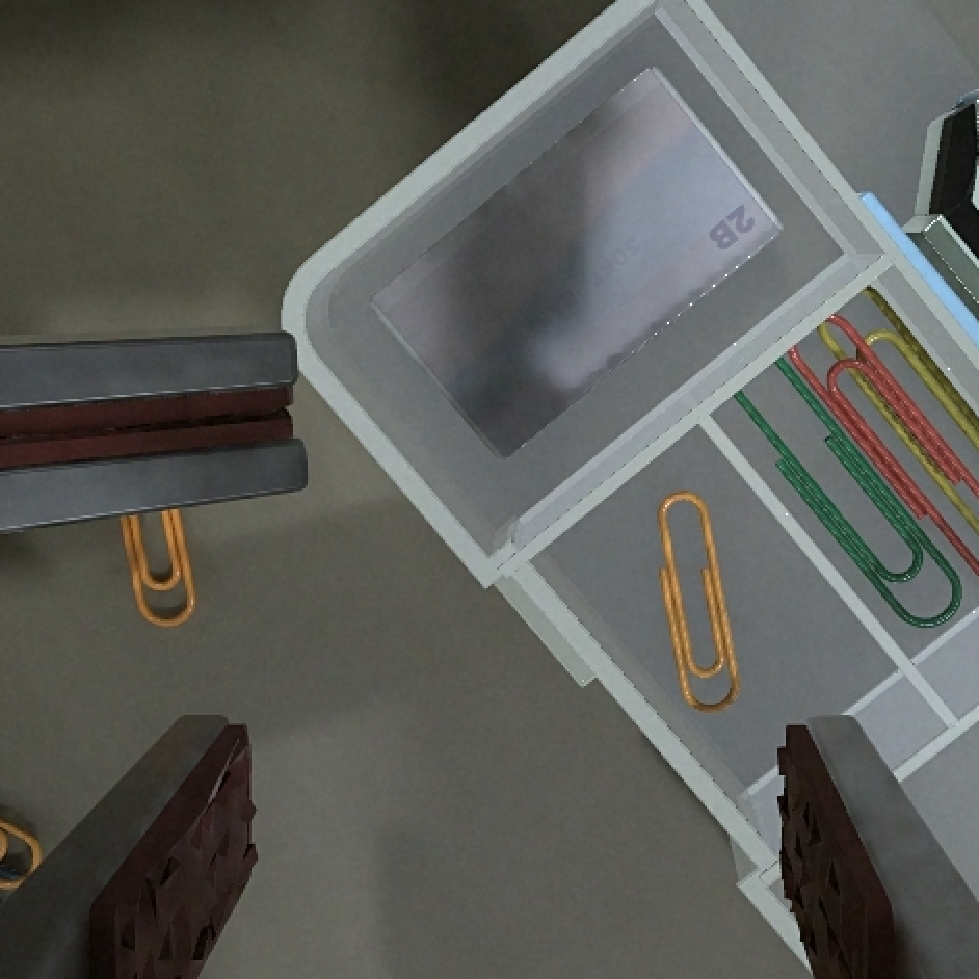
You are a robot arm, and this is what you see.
Set the gripper width for the eraser: how wide is it?
[A] 2.8cm [B] 5.3cm
[A]
wondering how long the eraser is
[A] 2.7cm [B] 5.0cm [C] 1.5cm [D] 0.8cm
[B]
What's the depth of the eraser in this frame?
[A] 10.7cm [B] 48.5cm [C] 17.7cm [D] 29.3cm
[C]
